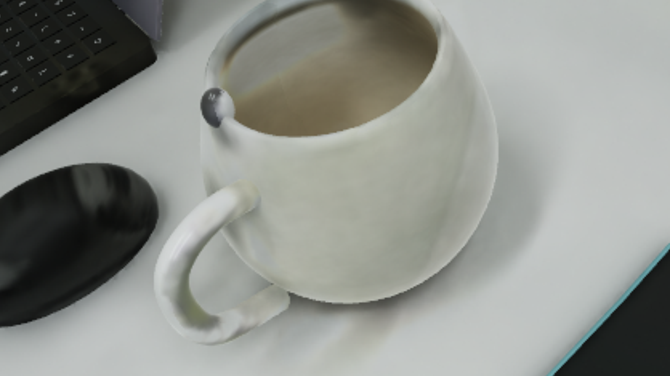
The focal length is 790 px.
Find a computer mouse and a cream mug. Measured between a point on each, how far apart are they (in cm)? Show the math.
Computer mouse: pixel (5, 285), depth ≈ 34.1 cm
Cream mug: pixel (366, 191), depth ≈ 26.3 cm
Difference across the image ≈ 15.3 cm
Depth difference = 34.1 - 26.3 = 7.8 cm
Total distance = √(difference across the image² + depth difference²) = √(15.3² + 7.8²) = 17.2 cm
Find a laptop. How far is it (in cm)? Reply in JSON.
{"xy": [12, 56], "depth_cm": 47.0}
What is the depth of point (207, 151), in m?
0.287
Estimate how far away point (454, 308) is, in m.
0.319
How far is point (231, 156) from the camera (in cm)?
27.1
